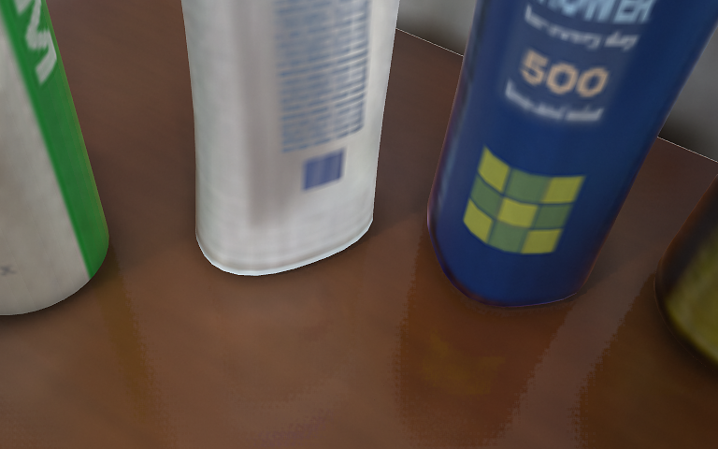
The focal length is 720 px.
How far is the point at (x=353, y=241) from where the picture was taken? Roughly 30.9 cm.
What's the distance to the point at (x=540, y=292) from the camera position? Roughly 28.7 cm.
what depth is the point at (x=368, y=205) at Roughly 30.2 cm.
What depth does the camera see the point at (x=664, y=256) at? Roughly 30.0 cm.
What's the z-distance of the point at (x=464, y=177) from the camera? Roughly 26.8 cm.
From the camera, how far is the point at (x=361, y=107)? Roughly 25.2 cm.
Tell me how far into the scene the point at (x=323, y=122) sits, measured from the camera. Roughly 24.6 cm.
